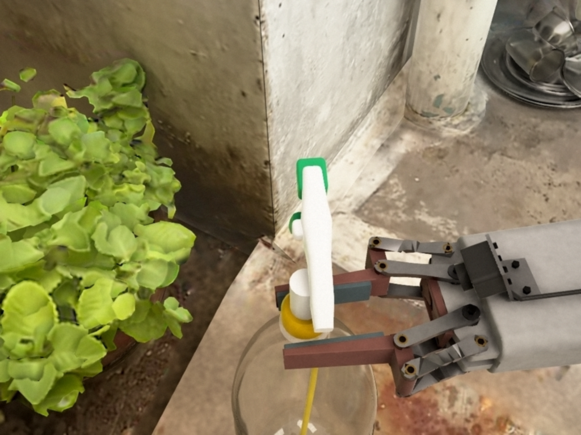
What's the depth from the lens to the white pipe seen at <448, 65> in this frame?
About 87.1 cm.
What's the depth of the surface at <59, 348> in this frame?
About 47.6 cm.
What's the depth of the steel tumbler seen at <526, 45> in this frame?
About 103.3 cm.
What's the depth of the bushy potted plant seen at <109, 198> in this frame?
About 54.6 cm.
